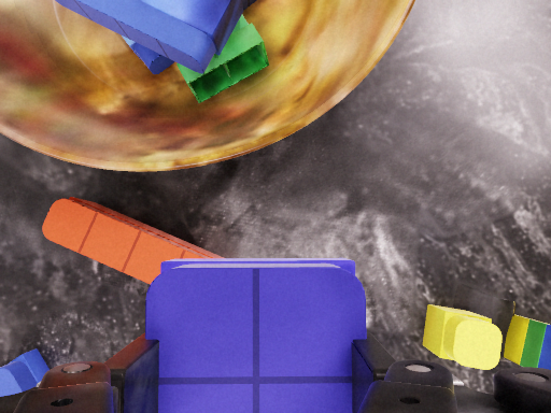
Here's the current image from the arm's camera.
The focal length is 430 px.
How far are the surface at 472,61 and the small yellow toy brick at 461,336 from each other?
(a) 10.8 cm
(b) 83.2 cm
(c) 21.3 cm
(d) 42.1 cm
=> c
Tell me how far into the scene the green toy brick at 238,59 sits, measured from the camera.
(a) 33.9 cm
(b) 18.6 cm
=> a
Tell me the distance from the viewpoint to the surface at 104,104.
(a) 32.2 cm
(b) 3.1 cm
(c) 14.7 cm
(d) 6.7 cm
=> a
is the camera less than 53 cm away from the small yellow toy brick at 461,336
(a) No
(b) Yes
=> b
